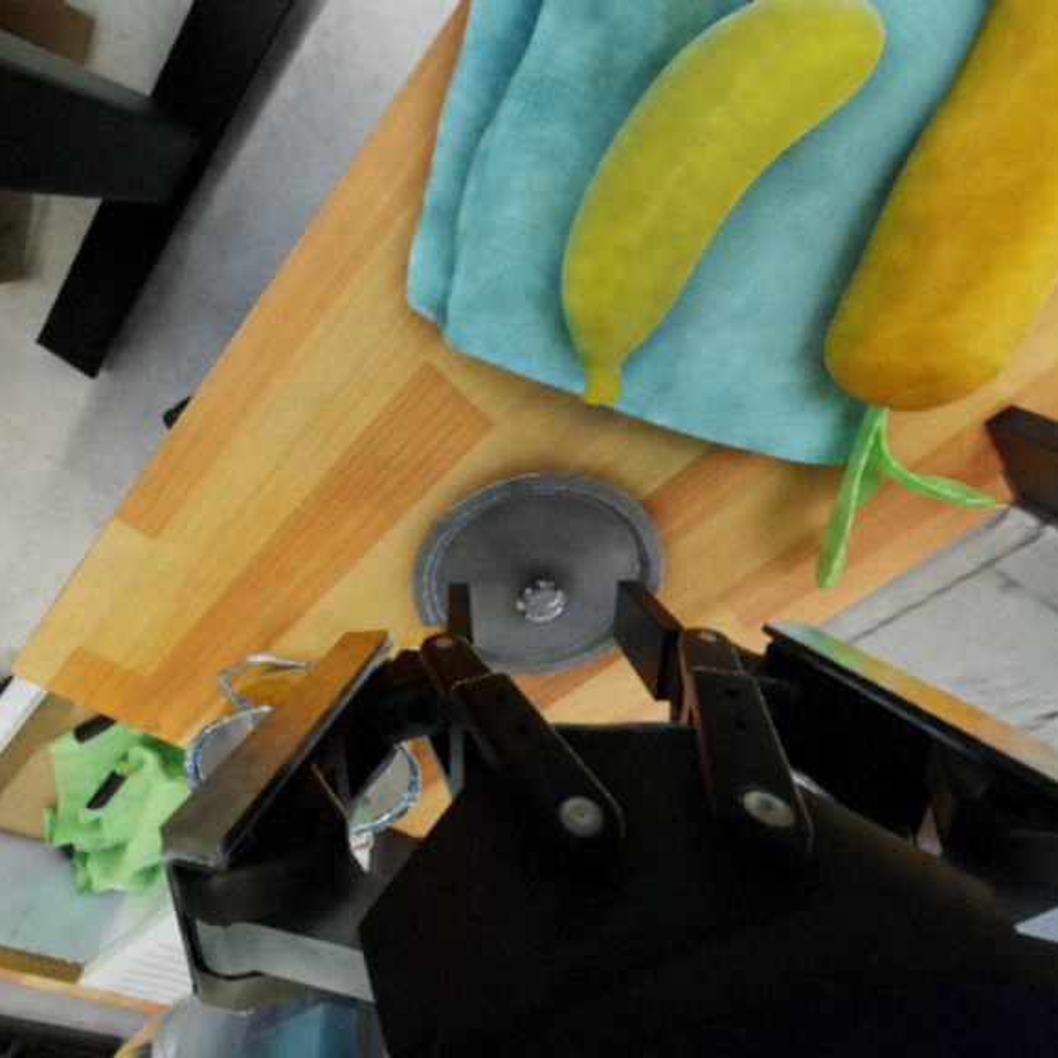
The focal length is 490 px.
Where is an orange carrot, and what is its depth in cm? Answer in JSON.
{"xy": [943, 234], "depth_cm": 10.7}
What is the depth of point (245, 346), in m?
0.148
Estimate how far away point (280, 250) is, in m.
0.629
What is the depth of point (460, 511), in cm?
17.6
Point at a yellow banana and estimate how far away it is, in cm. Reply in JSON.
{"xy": [686, 135], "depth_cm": 9.5}
